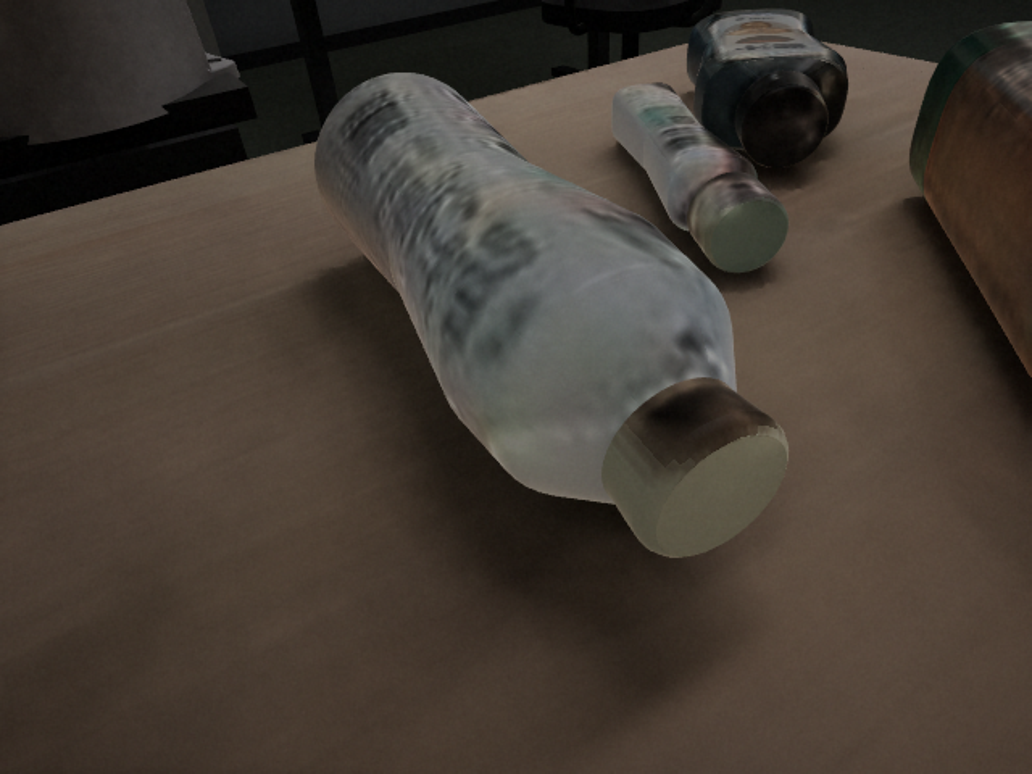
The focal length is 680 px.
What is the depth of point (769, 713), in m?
0.12
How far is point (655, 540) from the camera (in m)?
0.12
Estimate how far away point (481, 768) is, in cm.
11.7
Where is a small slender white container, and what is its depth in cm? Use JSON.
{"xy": [690, 158], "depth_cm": 24.8}
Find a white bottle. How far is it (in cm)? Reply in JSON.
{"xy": [578, 281], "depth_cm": 12.5}
